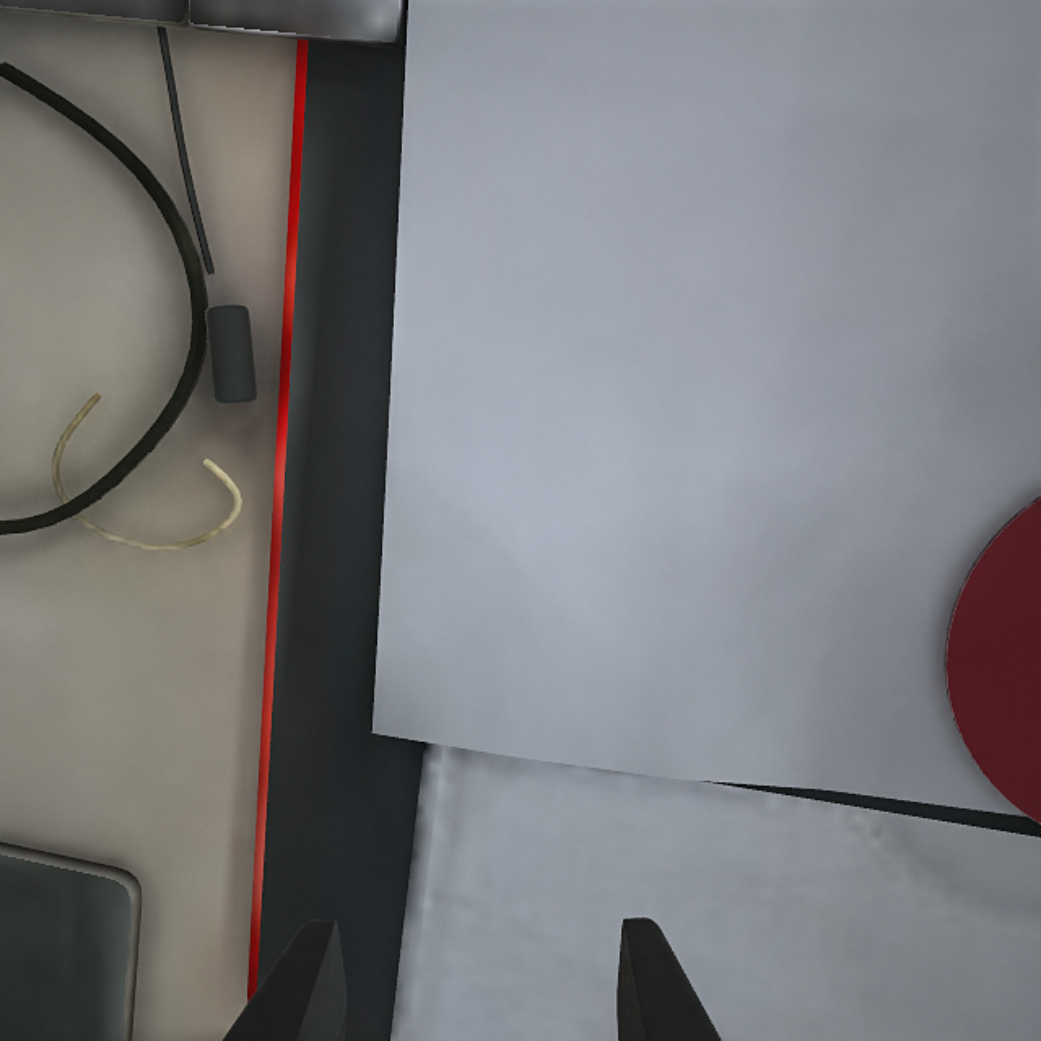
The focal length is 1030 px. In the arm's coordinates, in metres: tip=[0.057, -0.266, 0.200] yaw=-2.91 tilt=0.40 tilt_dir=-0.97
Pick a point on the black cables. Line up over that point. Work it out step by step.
Black cables: at (46, 98)
Spot straight below the gripper: (590, 630)
Error right in the image ~ -0.128 m
Error up in the image ~ 0.121 m
Image right, in the arm's axes = (cos(yaw), sin(yaw)) = (cos(-2.91), sin(-2.91)) = (-0.973, -0.230)
Image up, in the arm's axes = (-sin(yaw), cos(yaw)) = (0.230, -0.973)
Move = error right * image right + error up * image up = -0.128 * (-0.973, -0.230) + 0.121 * (0.230, -0.973) = (0.152, -0.088) m
Goal = tip + move = (0.057, -0.266) + (0.152, -0.088) = (0.209, -0.354) m
Length of the move = sqrt(0.152**2 + (-0.088)**2) = 0.176 m
Lined up before moving (within 0.02 m)? 0.176 >= 0.02, so no
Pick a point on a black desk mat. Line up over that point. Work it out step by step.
Black desk mat: at (331, 561)
Spot straight below the gripper: (590, 630)
Error right in the image ~ -0.063 m
Error up in the image ~ 0.013 m
Image right, in the arm's axes = (cos(yaw), sin(yaw)) = (cos(-2.91), sin(-2.91)) = (-0.973, -0.230)
Image up, in the arm's axes = (-sin(yaw), cos(yaw)) = (0.230, -0.973)
Move = error right * image right + error up * image up = -0.063 * (-0.973, -0.230) + 0.013 * (0.230, -0.973) = (0.064, 0.002) m
Goal = tip + move = (0.057, -0.266) + (0.064, 0.002) = (0.121, -0.264) m
Length of the move = sqrt(0.064**2 + 0.002**2) = 0.064 m
Lined up before moving (within 0.02 m)? 0.064 >= 0.02, so no
